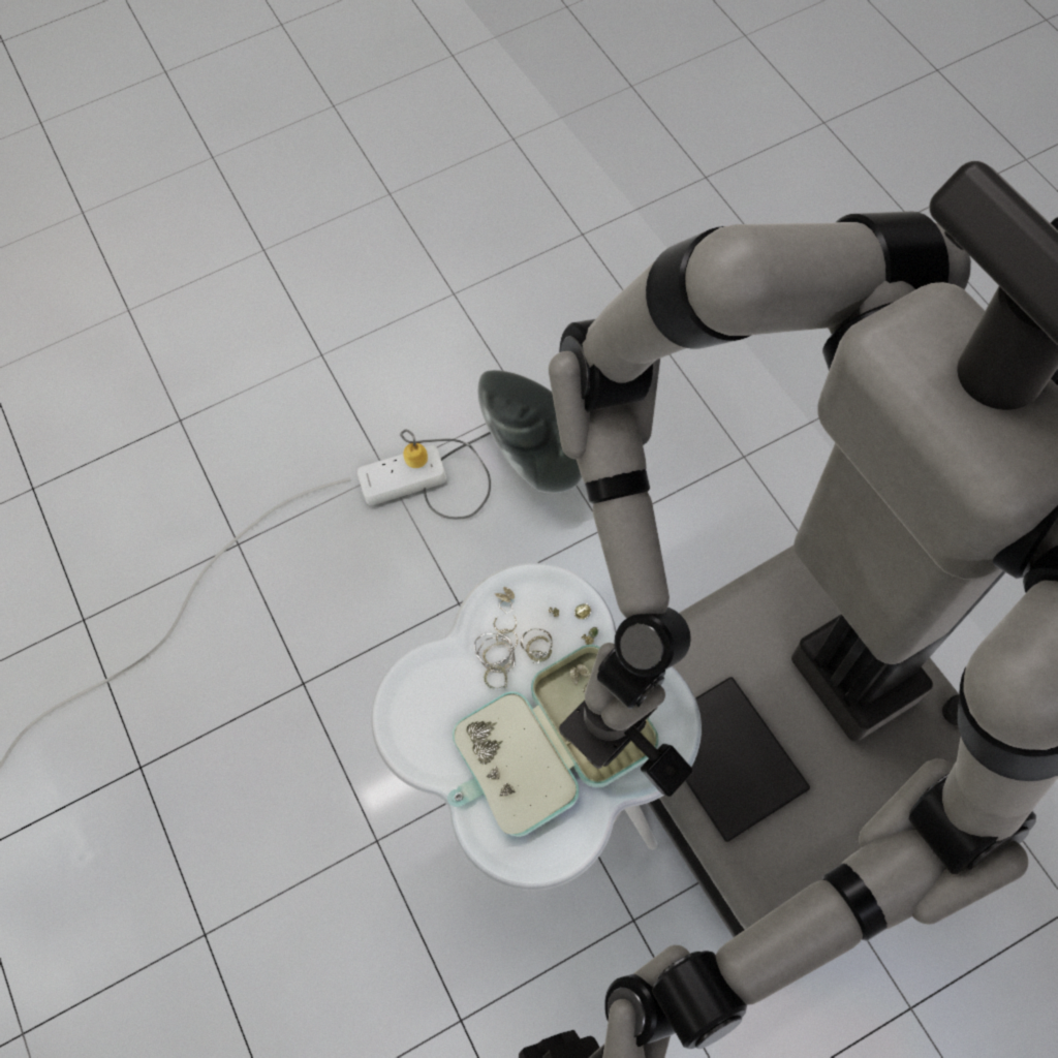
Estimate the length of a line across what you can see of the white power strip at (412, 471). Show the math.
True size ≈ 15.4 cm
Edges: (361, 487), (442, 462)
Apparent size = √((442 - 361)² + (487 - 462)²) = 85 px
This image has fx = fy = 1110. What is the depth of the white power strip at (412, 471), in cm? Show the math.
Distance = focal length · true size / apparent size = 1110 · 15.4 / 85 = 201.1 cm
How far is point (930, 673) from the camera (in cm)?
168.1
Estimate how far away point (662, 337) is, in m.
0.919
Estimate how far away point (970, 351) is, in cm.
76.4
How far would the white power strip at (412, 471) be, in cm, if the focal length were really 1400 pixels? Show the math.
Distance = focal length · true size / apparent size = 1400 · 15.4 / 85 = 253.6 cm
